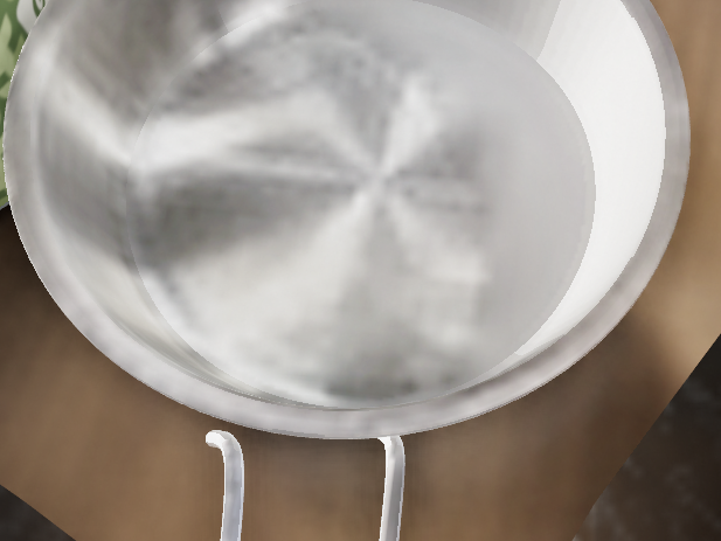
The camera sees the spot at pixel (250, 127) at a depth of 141 millimeters.
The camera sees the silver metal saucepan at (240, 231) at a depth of 133 millimeters.
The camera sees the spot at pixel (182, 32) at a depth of 141 millimeters.
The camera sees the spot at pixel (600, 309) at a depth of 98 millimeters.
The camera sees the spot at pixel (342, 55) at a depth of 147 millimeters.
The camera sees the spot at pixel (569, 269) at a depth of 127 millimeters.
